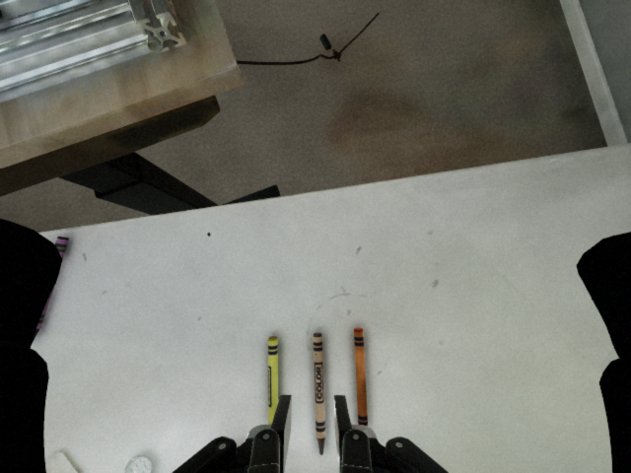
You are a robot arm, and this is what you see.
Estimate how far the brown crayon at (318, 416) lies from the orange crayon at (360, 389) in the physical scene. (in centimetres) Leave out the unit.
3.9
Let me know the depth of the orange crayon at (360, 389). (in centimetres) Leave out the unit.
19.4
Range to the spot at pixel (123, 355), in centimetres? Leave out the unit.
20.7
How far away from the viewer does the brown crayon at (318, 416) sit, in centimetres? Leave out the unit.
19.2
